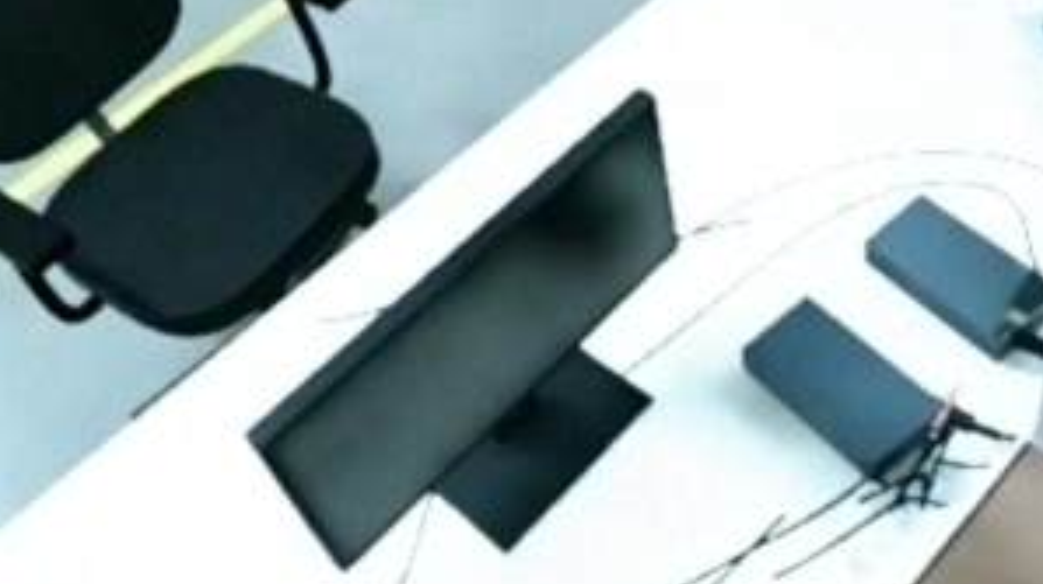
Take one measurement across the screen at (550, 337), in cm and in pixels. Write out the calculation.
Real span ≈ 46.3 cm
Endpoints: (318, 541), (677, 227)
Apparent span = √((677 - 318)² + (541 - 227)²) = 477 px
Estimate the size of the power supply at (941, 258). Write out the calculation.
Real span ≈ 19.0 cm
Endpoints: (889, 218), (1036, 332)
Apparent span = √((1036 - 889)² + (332 - 218)²) = 186 px
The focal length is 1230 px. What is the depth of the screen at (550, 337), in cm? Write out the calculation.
Depth = focal length · real span / apparent span = 1230 · 46.3 / 477 = 119.4 cm
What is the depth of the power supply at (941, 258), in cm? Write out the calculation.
Depth = focal length · real span / apparent span = 1230 · 19.0 / 186 = 125.6 cm
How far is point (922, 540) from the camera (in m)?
1.122
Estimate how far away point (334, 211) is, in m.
1.885
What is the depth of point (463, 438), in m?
1.143
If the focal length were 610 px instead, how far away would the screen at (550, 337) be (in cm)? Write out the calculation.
Depth = focal length · real span / apparent span = 610 · 46.3 / 477 = 59.2 cm
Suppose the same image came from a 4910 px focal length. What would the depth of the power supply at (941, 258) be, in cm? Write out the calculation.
Depth = focal length · real span / apparent span = 4910 · 19.0 / 186 = 501.6 cm
